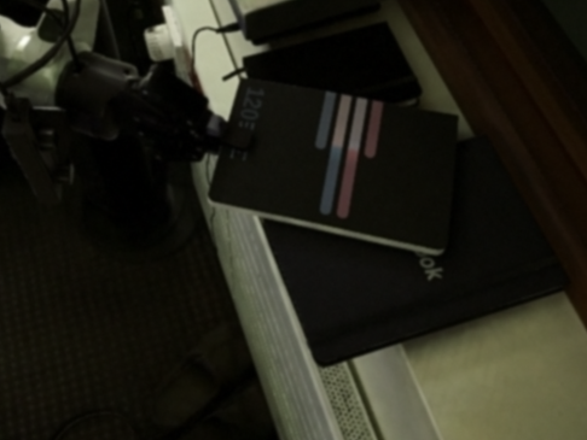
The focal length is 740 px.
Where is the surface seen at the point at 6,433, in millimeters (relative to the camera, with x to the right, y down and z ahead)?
(-623, 466, 1598)

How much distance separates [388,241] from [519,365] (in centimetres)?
13.0

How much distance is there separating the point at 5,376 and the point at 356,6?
4.250 feet

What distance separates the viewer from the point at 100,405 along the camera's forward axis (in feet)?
5.36

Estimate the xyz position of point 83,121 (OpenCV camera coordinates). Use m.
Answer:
(-0.187, -0.088, 0.640)

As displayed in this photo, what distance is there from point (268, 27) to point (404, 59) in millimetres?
129

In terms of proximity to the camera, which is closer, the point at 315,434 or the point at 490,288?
the point at 490,288

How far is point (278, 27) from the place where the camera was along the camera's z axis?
0.70 meters

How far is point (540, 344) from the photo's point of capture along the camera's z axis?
621mm

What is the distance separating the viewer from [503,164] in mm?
662

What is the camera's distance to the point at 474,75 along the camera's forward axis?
0.69 meters

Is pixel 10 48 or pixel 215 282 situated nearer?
pixel 10 48

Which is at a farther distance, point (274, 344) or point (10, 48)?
point (274, 344)

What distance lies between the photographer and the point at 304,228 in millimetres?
627

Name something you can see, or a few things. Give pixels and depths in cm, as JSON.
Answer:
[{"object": "book", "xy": [314, 157], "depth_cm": 64.3}, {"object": "large dark notebook", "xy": [332, 306], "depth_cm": 60.4}]

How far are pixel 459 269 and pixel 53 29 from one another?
39.5cm

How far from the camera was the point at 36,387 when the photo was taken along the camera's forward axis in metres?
1.64

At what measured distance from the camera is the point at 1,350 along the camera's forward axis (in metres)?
1.67
